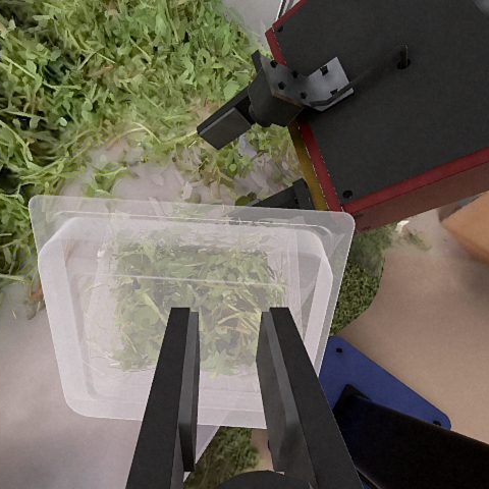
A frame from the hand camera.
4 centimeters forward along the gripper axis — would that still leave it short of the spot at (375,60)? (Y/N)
Y.
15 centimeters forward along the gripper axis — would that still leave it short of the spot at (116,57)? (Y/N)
Y.
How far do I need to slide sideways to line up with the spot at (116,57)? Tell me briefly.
It comes to 10.9 centimeters left.
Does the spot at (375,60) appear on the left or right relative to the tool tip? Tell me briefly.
Right.
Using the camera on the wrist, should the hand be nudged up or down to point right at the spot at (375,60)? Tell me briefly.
Move the hand up.
